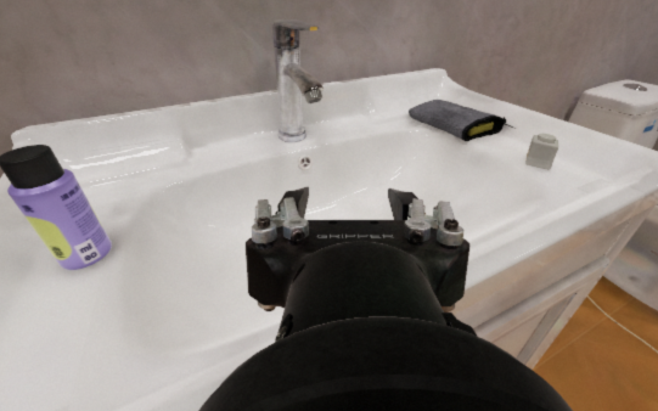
<question>Tell me: the pale gray block at pixel (539, 156) or the gray cloth at pixel (442, 118), which is nearer the camera?
1) the gray cloth 2) the pale gray block</question>
<answer>2) the pale gray block</answer>
<question>camera to the purple bottle at pixel (76, 236) distance pls
1) 11.1 in 2) 19.9 in</question>
<answer>1) 11.1 in</answer>
<question>Is the tap lever at pixel (281, 31) less than 6.8 in out from the lens?
1) Yes 2) No</question>
<answer>2) No</answer>
<question>How far from the camera would you say the point at (594, 133) is?
1) 8.7 in 2) 17.2 in</question>
<answer>2) 17.2 in</answer>
<question>Checking: how far is the point at (93, 26) from my camera right now?
1) 27.2 in 2) 15.8 in 3) 46.9 in</question>
<answer>2) 15.8 in</answer>
<question>How far into the scene is the point at (358, 125), counting from the camera?
1) 23.0 in 2) 12.1 in</question>
<answer>1) 23.0 in</answer>
